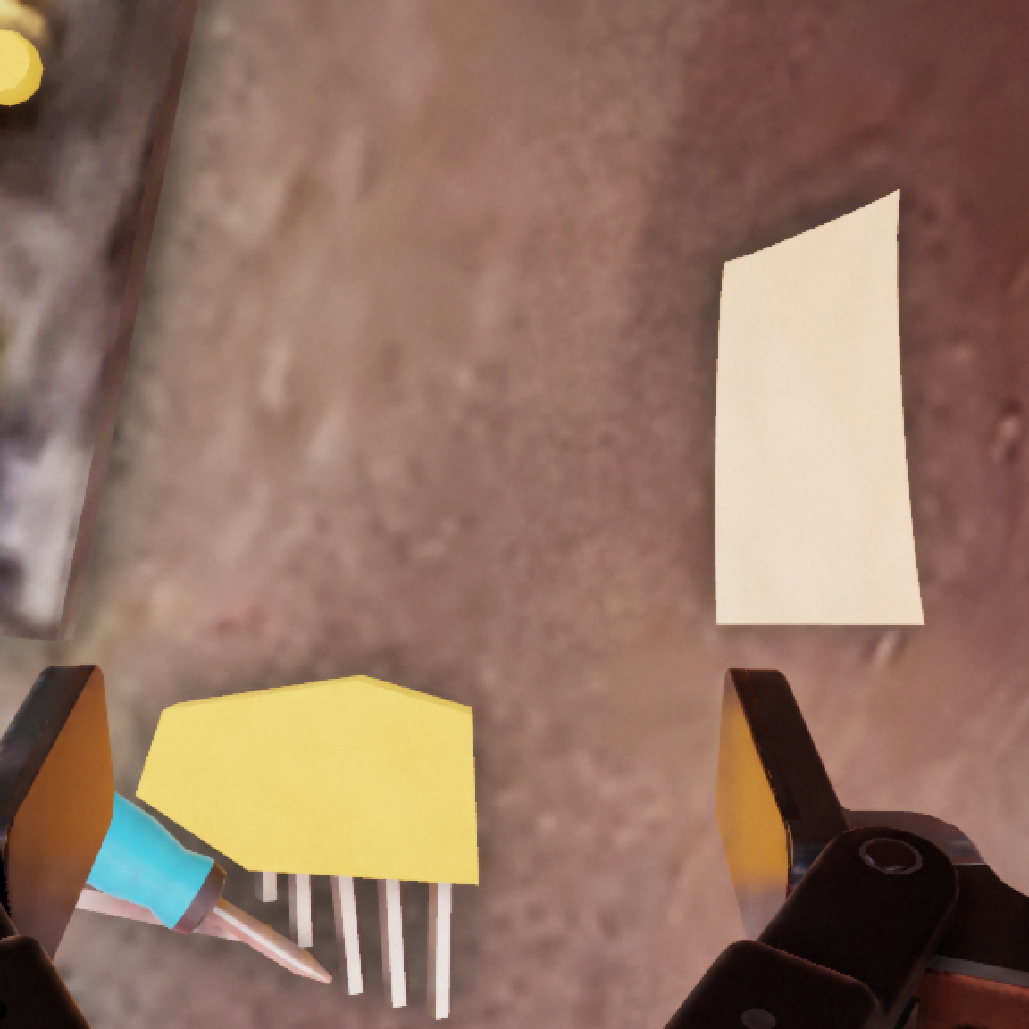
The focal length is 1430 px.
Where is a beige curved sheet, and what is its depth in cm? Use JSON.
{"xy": [822, 293], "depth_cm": 31.9}
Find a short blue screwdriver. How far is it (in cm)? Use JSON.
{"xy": [181, 904], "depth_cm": 31.1}
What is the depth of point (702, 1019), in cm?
10.1
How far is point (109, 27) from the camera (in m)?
0.302
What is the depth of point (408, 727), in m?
0.312
